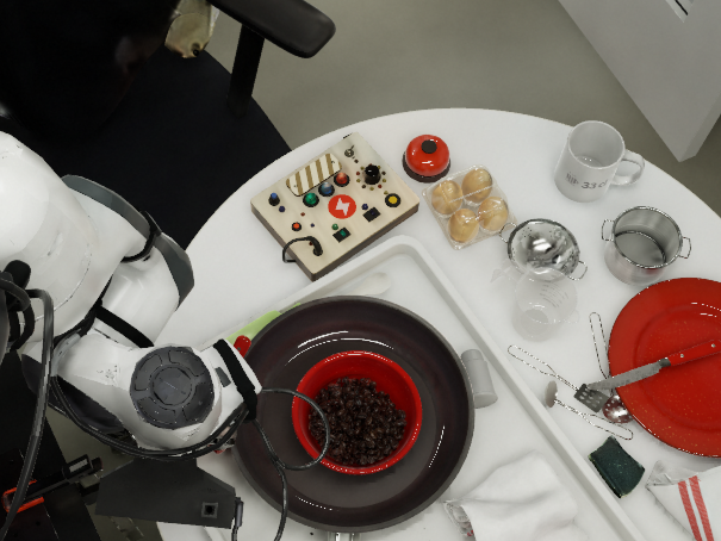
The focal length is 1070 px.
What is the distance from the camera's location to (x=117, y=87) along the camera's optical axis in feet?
6.24

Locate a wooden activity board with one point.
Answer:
[358,199]

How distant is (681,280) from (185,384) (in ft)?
2.77

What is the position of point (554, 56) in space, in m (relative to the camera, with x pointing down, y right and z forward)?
(-0.520, 0.472, 2.607)

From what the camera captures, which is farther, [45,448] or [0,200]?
[45,448]

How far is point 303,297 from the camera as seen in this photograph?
1.45 metres

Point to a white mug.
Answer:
(585,168)

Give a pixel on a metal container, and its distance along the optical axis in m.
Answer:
[633,248], 1.535 m

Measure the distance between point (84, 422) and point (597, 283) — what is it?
0.84m

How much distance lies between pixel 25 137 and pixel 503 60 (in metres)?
1.20

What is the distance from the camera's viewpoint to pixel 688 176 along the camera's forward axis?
2466 mm

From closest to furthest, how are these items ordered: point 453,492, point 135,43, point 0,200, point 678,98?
point 0,200 < point 453,492 < point 135,43 < point 678,98

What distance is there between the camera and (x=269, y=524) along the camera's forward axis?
1.33 metres

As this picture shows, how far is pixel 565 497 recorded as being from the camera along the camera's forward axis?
1309mm

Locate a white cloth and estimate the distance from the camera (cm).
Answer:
[541, 529], 130.8 cm

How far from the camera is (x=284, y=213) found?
4.942ft

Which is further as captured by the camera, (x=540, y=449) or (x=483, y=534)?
(x=540, y=449)

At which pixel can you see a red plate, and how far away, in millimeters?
(703, 412), 1425 millimeters

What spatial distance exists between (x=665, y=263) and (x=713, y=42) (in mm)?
917

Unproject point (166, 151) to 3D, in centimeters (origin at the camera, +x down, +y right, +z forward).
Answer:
(-20.9, -34.2, 189.4)

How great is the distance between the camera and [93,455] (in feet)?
6.93

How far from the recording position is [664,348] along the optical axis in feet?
4.81
